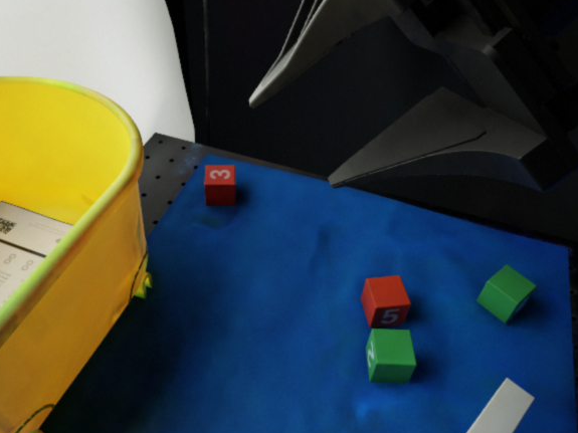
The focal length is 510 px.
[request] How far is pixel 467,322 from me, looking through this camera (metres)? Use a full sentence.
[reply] From where the picture was taken, pixel 467,322 is about 0.437 meters away.
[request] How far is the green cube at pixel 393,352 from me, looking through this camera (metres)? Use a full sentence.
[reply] From where the picture was taken, the green cube at pixel 393,352 is about 0.378 meters away.
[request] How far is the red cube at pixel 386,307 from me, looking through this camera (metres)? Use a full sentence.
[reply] From where the picture was taken, the red cube at pixel 386,307 is about 0.406 meters away.
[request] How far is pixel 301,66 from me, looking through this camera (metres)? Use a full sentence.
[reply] From where the picture was taken, pixel 301,66 is about 0.221 meters away.
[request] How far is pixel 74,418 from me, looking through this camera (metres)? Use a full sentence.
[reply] From where the picture was taken, pixel 74,418 is about 0.361 meters away.
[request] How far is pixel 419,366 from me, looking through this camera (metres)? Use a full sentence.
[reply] From where the picture was taken, pixel 419,366 is about 0.403 meters away.
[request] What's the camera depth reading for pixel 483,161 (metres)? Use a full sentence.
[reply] From the viewpoint of this photo, pixel 483,161 is 0.210 meters away.
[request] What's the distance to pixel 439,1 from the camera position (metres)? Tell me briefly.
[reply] The range from the camera to pixel 439,1 is 0.206 meters.
